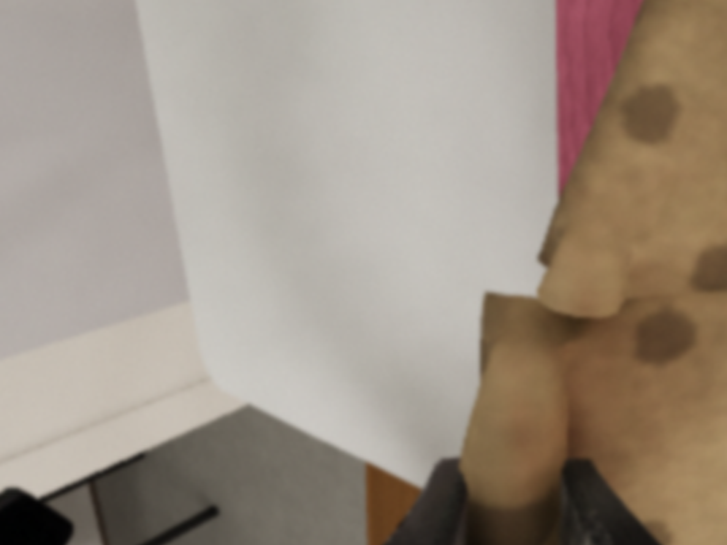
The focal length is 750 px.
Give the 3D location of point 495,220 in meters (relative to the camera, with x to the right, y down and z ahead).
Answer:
(0.065, -0.024, 0.359)

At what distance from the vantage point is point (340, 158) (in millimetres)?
432

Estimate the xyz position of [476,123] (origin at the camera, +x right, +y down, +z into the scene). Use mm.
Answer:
(55, -69, 353)

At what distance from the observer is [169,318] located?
1.48 m

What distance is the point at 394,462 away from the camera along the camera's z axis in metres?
0.47

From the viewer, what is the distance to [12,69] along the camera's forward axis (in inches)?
27.47

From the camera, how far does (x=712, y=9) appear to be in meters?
0.11

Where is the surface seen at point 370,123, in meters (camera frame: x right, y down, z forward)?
(0.007, -0.077, 0.406)

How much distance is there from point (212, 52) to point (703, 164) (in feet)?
1.41

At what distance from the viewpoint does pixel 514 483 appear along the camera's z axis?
8.9 cm

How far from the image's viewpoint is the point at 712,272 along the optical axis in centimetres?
10.3

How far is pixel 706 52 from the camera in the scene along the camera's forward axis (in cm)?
10.8

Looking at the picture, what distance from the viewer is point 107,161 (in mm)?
811
